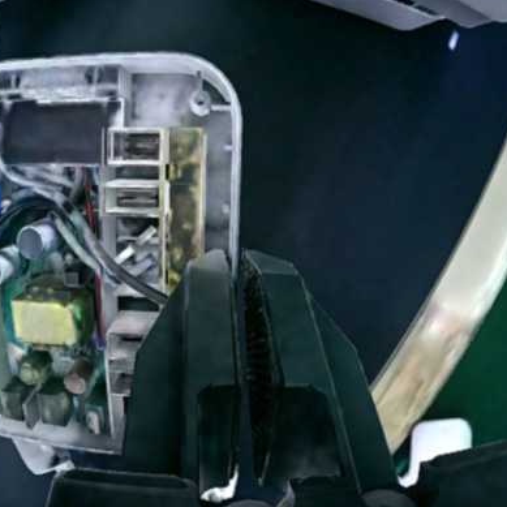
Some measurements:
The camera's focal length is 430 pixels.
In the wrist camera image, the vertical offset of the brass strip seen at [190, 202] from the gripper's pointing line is 1.2 centimeters up.
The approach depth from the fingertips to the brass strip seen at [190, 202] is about 0.6 centimeters.
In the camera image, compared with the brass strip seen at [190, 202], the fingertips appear lower.
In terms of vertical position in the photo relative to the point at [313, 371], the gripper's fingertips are further up.
